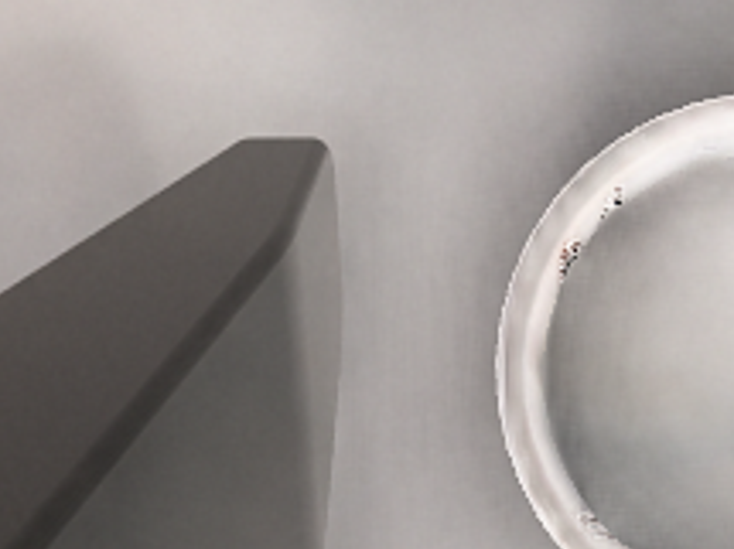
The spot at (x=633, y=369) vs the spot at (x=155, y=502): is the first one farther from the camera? Yes
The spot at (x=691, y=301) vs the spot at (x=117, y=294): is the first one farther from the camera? Yes
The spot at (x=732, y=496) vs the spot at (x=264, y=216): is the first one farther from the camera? Yes
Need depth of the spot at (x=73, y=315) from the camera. Roughly 9 centimeters
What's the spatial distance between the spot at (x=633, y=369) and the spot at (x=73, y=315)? Roughly 5 centimeters
